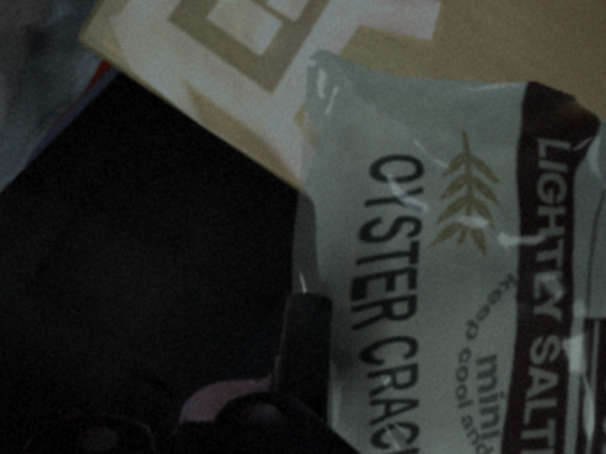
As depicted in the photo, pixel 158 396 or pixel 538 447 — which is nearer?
pixel 538 447

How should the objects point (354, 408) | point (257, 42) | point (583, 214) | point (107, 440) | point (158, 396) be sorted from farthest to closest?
point (158, 396), point (257, 42), point (354, 408), point (583, 214), point (107, 440)

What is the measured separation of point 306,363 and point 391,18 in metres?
0.215

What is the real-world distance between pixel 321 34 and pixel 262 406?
23.0 cm

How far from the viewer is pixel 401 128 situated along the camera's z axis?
0.448 feet

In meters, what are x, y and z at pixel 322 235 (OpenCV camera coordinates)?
(0.003, 0.001, 0.150)

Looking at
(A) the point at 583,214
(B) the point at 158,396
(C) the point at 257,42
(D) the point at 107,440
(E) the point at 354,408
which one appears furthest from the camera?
(B) the point at 158,396

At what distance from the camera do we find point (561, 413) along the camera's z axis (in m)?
0.144

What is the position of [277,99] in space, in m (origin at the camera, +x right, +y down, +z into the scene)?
(-0.009, -0.043, 0.341)

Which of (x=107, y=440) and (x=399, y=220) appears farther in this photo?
(x=399, y=220)

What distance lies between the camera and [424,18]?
12.87 inches

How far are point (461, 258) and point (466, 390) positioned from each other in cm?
2.3

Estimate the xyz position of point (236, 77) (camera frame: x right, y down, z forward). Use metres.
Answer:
(-0.022, -0.051, 0.339)

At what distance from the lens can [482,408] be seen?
147 millimetres

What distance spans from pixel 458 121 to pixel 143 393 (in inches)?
43.71

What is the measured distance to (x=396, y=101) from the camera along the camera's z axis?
141mm

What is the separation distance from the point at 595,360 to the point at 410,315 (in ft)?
0.089

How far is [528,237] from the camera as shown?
0.435ft

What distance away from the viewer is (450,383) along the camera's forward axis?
146 mm

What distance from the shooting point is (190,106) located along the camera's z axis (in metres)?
0.344

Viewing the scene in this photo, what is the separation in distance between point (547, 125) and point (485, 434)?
0.048 meters

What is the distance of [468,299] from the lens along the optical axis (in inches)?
5.47

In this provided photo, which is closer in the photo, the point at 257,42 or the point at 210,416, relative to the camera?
the point at 210,416
